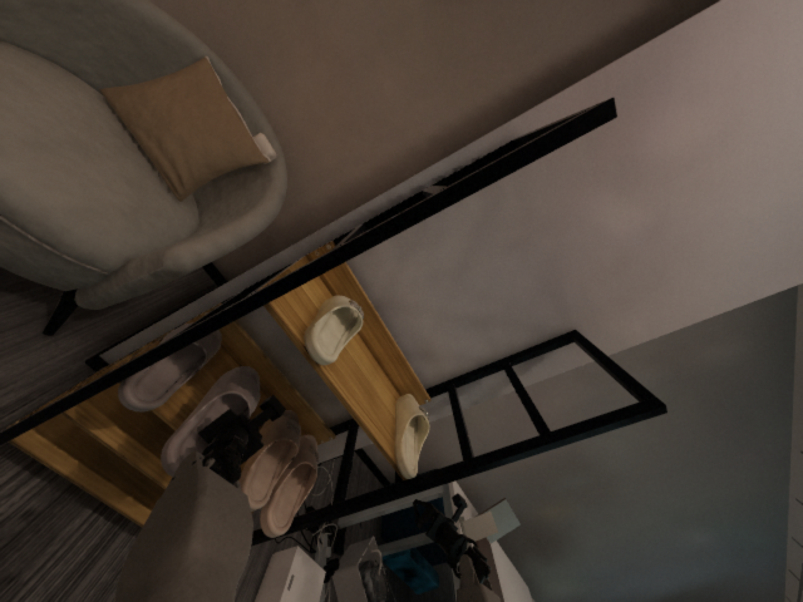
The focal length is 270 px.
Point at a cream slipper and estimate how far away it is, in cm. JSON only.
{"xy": [326, 337], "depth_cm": 55.0}
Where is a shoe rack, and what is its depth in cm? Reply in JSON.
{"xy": [134, 483], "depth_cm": 76.4}
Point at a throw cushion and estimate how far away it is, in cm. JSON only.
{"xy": [185, 100], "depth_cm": 88.8}
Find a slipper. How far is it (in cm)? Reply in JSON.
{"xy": [296, 485], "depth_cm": 77.6}
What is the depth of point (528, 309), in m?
0.785
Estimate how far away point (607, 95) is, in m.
0.580
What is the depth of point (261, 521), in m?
0.660
